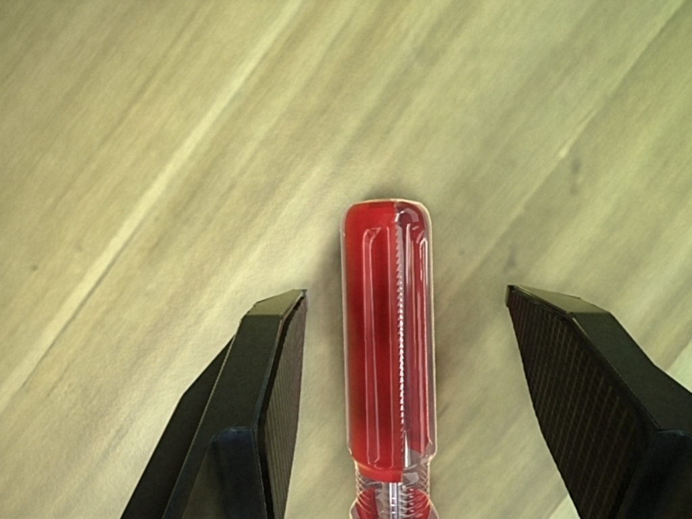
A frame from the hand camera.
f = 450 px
hand move to the surface at 643,345: 6.8 centimeters to the right, 1.9 centimeters down, 0.6 centimeters forward
fingertip-to-surface at 643,332 distance: 7.0 centimeters
the surface at 515,11 left/right from fingers: 3.1 centimeters to the right
tool tip to the surface at 515,11 along axis: 4.6 centimeters
